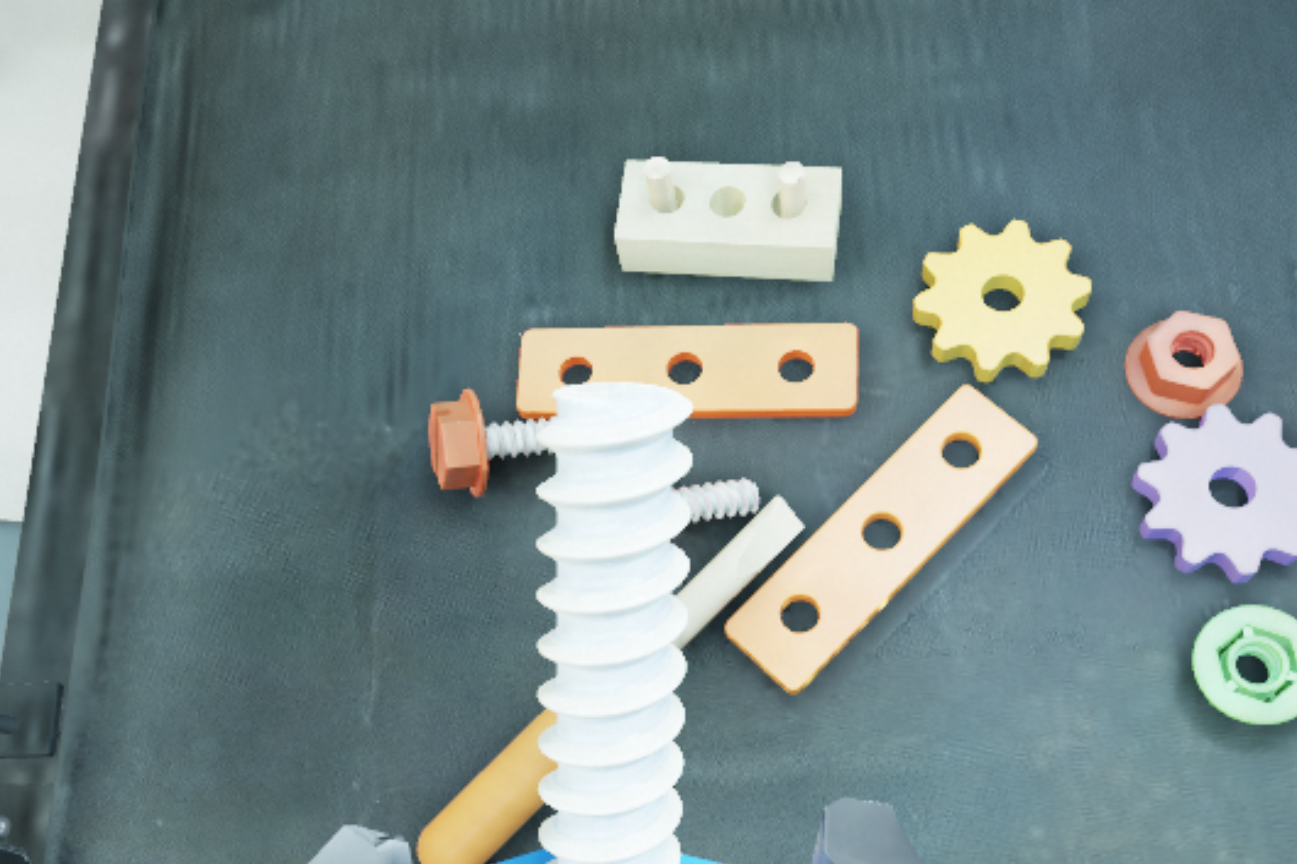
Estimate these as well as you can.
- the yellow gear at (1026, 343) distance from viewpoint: 42.9 cm
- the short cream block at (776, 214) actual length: 7.1 cm
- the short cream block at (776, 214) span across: 3.5 cm
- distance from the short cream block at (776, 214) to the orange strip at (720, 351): 5.1 cm
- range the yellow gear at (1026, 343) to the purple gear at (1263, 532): 9.0 cm
